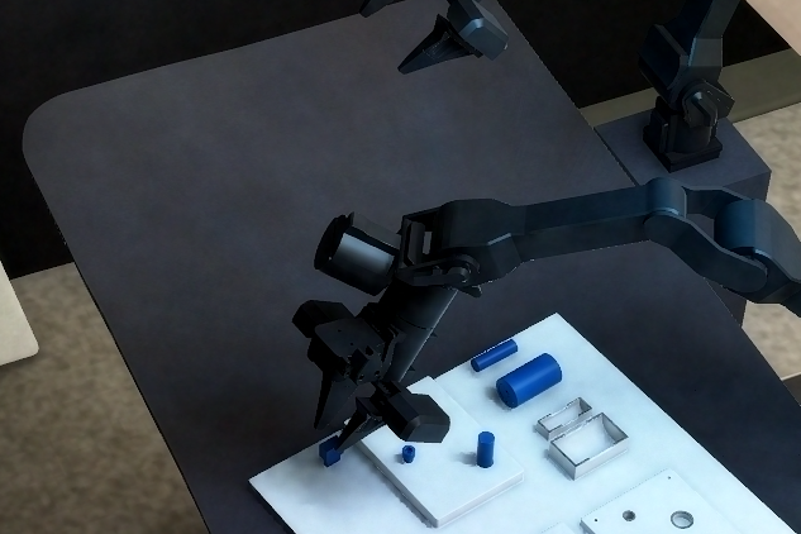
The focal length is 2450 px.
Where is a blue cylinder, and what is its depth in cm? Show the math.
Pixel: (539, 367)
Edges: (499, 397), (557, 364)
Span in pixels = √((557 − 499)² + (397 − 364)²) = 67 px
Physical span ≈ 6.5 cm
Depth = focal length × physical span ÷ span in pixels = 2450 × 6.5 ÷ 67 = 237.7 cm
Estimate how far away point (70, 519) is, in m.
3.470
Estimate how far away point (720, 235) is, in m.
2.169
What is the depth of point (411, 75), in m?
2.779
